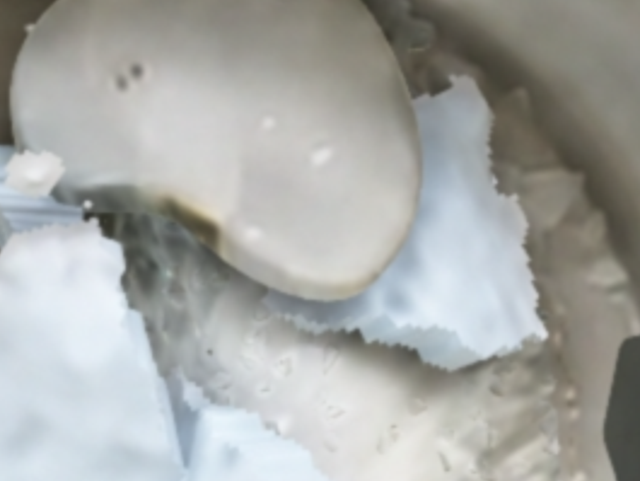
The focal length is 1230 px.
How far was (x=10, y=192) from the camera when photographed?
17.3cm

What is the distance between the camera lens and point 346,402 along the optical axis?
194 millimetres

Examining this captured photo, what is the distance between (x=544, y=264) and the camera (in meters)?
0.215

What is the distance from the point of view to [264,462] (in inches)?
6.56

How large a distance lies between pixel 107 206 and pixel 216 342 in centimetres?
2.8

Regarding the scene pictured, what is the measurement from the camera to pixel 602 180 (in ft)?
0.703

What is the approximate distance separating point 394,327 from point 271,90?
0.131 ft

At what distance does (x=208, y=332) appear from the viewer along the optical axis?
18.7 centimetres

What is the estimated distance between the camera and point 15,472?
0.563 ft

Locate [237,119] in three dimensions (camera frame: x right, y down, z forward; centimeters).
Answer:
(-1.2, -1.8, 18.2)

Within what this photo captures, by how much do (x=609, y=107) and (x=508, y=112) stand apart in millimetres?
21

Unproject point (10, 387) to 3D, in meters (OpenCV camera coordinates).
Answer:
(-0.043, 0.020, 0.169)

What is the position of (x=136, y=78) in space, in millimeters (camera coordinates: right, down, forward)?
(-27, -24, 181)

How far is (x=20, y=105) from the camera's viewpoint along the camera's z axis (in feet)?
0.566

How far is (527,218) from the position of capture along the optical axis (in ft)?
0.705
